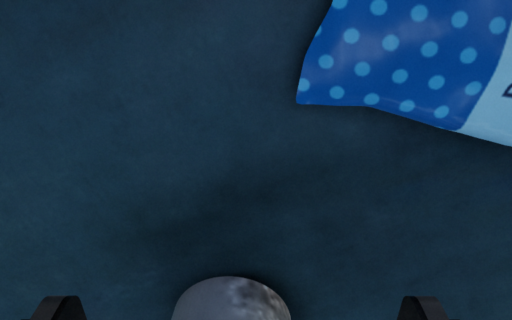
- fingertip-to-point at column 183, row 120 displacement: left 2 centimetres, up 3 centimetres, forward 5 centimetres
- end effector to the point at column 369, row 256 axial: 5 centimetres
- Up/down (gripper camera) from the tool axis to the point at column 329, row 41: up
